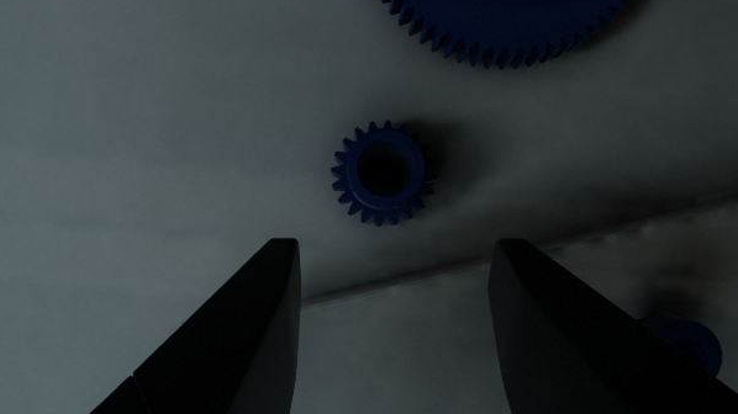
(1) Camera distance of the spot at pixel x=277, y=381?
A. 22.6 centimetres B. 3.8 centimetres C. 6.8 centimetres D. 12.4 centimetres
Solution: C
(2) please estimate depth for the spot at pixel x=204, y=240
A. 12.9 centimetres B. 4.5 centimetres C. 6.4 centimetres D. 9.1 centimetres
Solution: A
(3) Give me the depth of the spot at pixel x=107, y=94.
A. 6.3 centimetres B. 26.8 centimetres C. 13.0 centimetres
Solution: C
